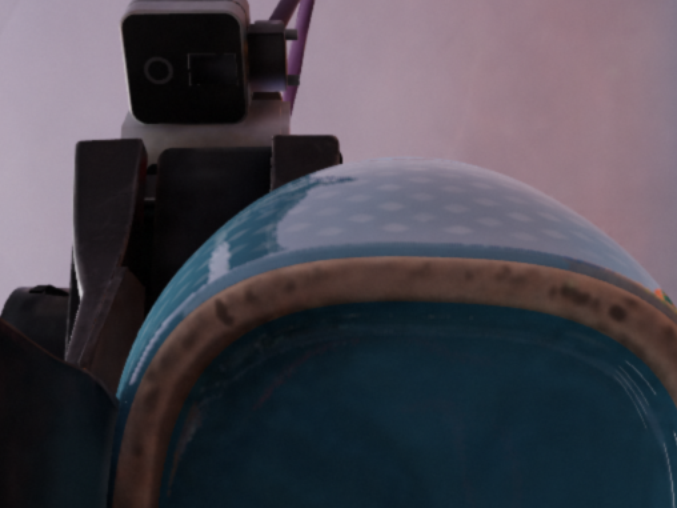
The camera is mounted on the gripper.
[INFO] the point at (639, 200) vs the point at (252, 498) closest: The point at (252, 498).
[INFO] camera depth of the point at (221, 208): 31.6 cm.
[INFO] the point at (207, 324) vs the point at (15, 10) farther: The point at (15, 10).
